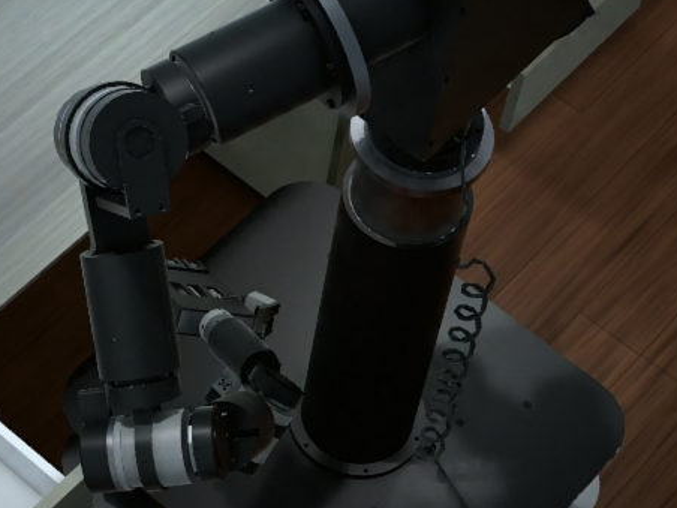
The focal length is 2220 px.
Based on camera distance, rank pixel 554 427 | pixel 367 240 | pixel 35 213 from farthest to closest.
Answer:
pixel 554 427 > pixel 35 213 > pixel 367 240

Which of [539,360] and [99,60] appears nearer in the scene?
[99,60]

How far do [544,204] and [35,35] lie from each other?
1156mm

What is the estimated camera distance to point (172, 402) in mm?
3047

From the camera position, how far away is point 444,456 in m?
3.046

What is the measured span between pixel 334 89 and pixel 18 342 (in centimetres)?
155.0

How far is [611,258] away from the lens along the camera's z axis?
3.763m

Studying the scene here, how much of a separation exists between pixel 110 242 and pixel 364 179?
1.583ft

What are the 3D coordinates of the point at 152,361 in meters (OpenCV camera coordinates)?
(-0.180, 0.104, 2.135)

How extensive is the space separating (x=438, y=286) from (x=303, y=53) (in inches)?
26.00

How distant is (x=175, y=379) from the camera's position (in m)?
2.162

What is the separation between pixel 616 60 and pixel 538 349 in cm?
100.1

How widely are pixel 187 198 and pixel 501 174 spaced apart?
54.6 centimetres

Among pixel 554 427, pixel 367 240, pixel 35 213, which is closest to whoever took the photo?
pixel 367 240

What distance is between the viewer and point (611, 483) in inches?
138.60

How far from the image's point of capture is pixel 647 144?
3909 mm

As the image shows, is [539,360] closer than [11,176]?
No

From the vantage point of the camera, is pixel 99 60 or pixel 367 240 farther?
pixel 99 60

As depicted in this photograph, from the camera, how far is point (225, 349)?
8.177 feet

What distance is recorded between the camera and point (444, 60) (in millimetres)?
2160

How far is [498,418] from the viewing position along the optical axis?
308.9 cm

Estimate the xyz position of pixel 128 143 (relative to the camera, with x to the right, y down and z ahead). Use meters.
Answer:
(-0.190, -0.100, 1.998)

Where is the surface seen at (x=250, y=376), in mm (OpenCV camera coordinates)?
(-96, 135, 2430)
